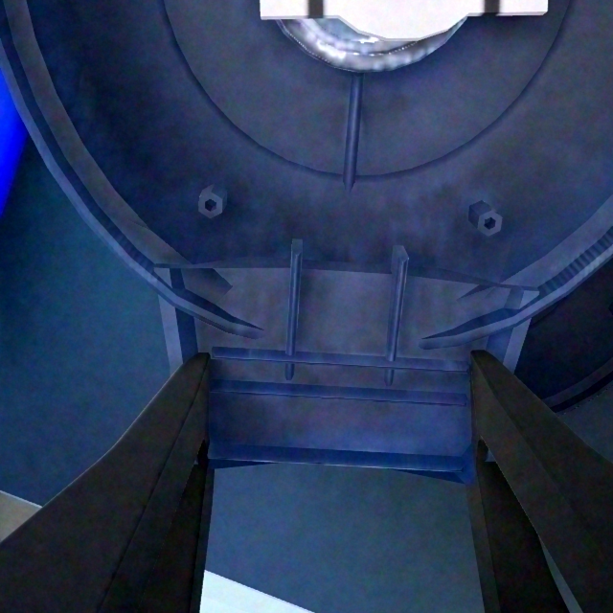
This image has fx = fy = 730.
Between the point at (62, 579) and the point at (179, 400), which is at greater depth?
The point at (179, 400).
What's the depth of the point at (434, 232) in this frame, in mm?
120 millimeters.
Checking: how far is the point at (253, 260) from the point at (179, 400), in mm?
28 millimeters.
What is the Euclidean distance between the point at (42, 137) and the point at (191, 426), in mm?
45 millimeters.
What's the distance between the point at (434, 232) and the point at (62, 579), in mm?
79 millimeters.
From this vantage point, how far off is the point at (200, 72), in mm?
116 millimeters.
Quick one: depth of the point at (42, 137), in mm?
102 millimeters.
